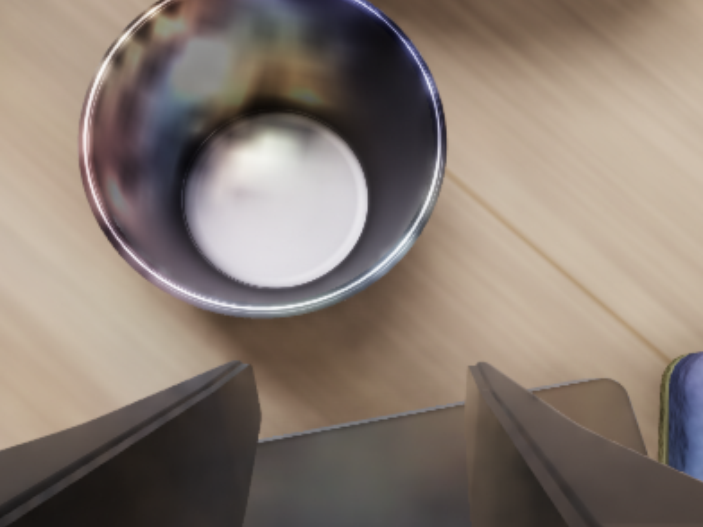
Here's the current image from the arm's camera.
Can you estimate how far the shiny metal cup seen at (214, 164) is from the spot at (291, 416)? Use a full sentence.
The distance separating the spot at (291, 416) and the shiny metal cup seen at (214, 164) is roughly 6.9 centimeters.
how far away is the shiny metal cup seen at (214, 164) from the camera in this shot
Use a full sentence.
The shiny metal cup seen at (214, 164) is at a depth of 21.9 centimeters.
How much distance lies between the spot at (422, 133) and the spot at (390, 366), point to point? Use a full sentence.
A straight line from the spot at (422, 133) to the spot at (390, 366) would be 6.8 centimeters long.
Please compute the straight-line distance between the spot at (355, 167) and the spot at (544, 99). Reply in plain English.
Straight-line distance, the spot at (355, 167) to the spot at (544, 99): 5.9 centimeters.
